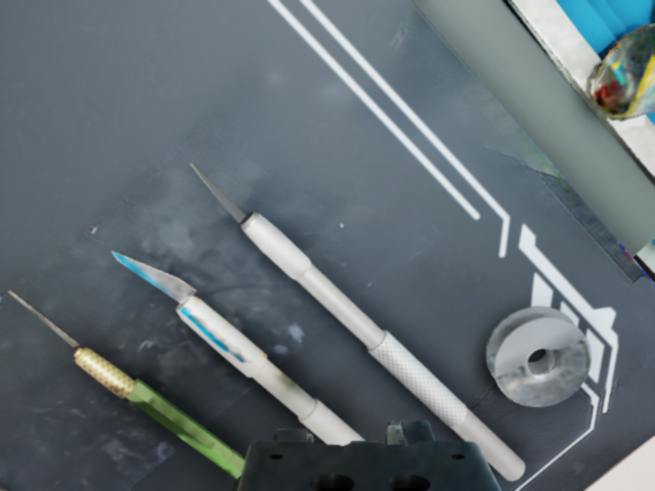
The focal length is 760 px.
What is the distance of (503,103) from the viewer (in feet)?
0.699

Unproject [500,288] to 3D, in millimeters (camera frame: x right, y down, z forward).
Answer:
(51, 13, 225)

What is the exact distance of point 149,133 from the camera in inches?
7.85

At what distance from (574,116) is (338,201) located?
72 mm

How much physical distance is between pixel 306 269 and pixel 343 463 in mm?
106

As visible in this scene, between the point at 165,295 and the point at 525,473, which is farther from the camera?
the point at 525,473

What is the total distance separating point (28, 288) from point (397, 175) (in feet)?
0.351

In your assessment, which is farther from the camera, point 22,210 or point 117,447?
point 117,447

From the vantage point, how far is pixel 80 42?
0.623 feet

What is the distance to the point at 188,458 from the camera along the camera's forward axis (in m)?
0.235

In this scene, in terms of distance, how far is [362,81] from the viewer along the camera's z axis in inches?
7.88

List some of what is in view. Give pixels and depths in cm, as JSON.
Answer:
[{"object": "silver craft knife", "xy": [291, 260], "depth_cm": 20.7}, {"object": "grey spool", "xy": [546, 330], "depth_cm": 22.1}]

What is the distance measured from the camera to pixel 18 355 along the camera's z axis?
0.218 m

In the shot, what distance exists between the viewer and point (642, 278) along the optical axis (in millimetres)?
229

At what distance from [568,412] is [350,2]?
144mm

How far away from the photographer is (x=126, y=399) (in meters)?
0.226

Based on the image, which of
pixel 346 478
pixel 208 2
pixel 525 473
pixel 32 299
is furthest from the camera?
pixel 525 473

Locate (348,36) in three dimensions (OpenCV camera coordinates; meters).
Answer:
(0.005, -0.054, 0.196)
